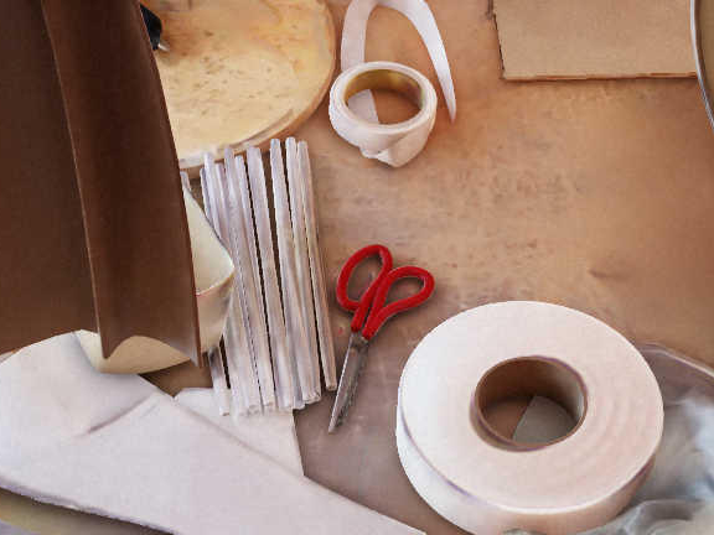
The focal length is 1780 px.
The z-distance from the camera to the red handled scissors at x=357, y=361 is 1.50 meters.
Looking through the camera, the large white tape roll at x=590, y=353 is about 1.45 meters away.
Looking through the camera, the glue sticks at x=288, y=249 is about 1.56 meters away.
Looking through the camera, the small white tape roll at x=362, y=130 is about 1.65 meters away.
